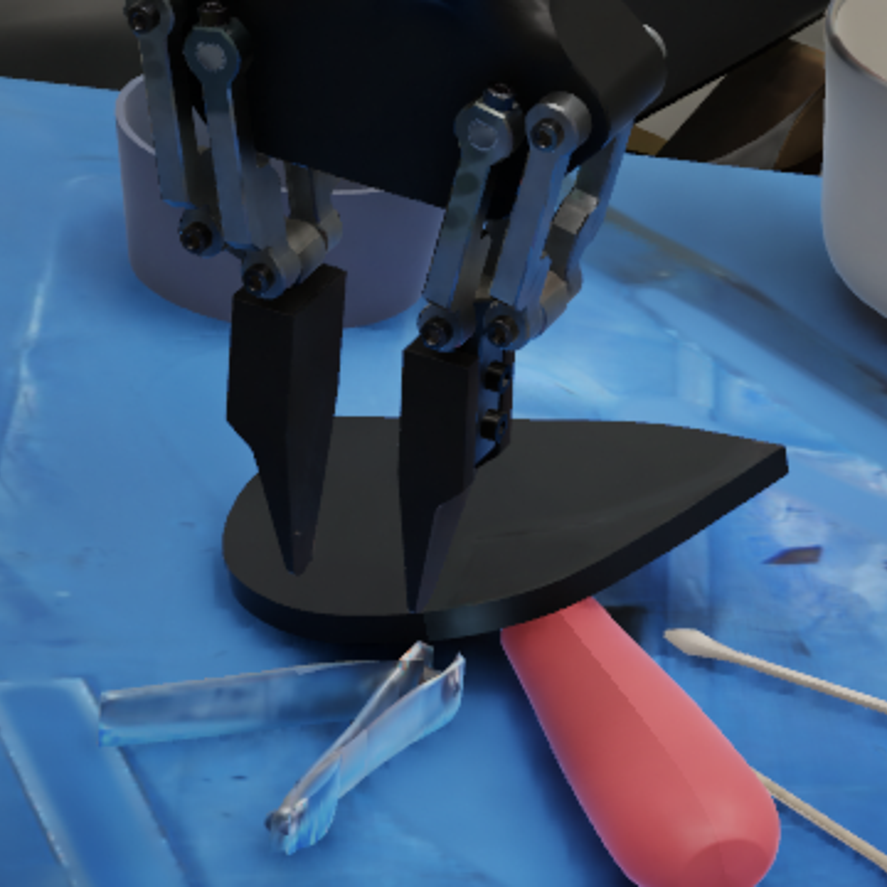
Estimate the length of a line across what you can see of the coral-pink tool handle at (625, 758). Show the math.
Actual span ≈ 2.9 cm
Opposite edges: (574, 793), (700, 709)
Span in the image = √((700 − 574)² + (793 − 709)²) = 151 px
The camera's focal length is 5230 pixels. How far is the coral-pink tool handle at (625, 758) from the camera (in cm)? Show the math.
Distance = focal length × actual span / span in the image = 5230 × 2.9 / 151 = 100.4 cm
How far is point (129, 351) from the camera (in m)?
1.147
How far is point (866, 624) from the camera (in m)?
1.075
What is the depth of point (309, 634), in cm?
102.9
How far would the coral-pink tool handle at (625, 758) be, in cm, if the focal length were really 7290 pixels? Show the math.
Distance = focal length × actual span / span in the image = 7290 × 2.9 / 151 = 140.0 cm
